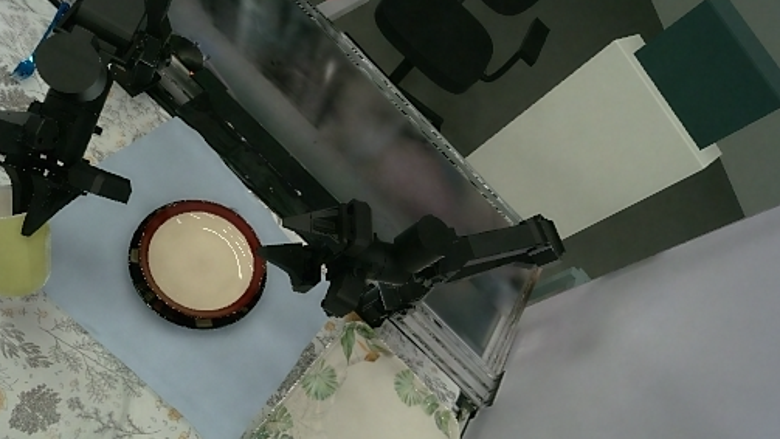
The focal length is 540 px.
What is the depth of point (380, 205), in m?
1.18
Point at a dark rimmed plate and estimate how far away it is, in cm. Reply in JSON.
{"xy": [180, 321], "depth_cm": 83.0}
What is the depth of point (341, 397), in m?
0.94
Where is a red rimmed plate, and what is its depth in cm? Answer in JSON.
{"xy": [200, 278], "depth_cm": 88.1}
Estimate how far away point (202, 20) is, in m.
1.14
